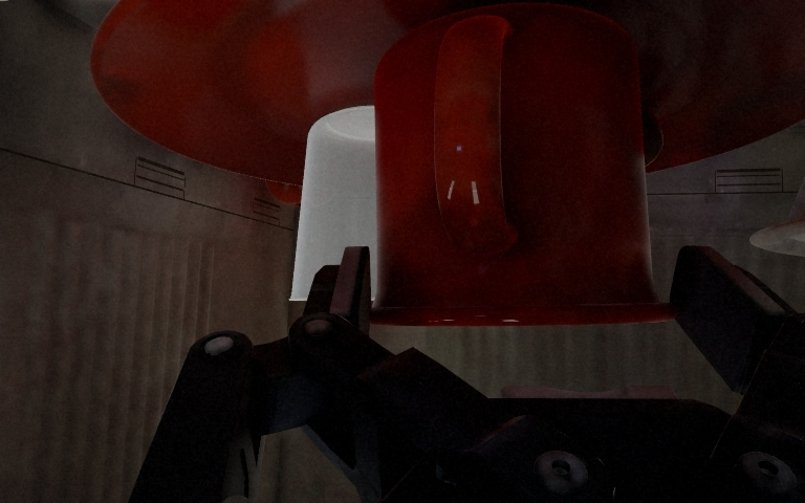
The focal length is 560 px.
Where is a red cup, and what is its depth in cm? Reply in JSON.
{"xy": [482, 121], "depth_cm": 10.5}
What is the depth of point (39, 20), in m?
0.203
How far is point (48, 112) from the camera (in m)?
0.208
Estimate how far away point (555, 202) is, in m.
0.133
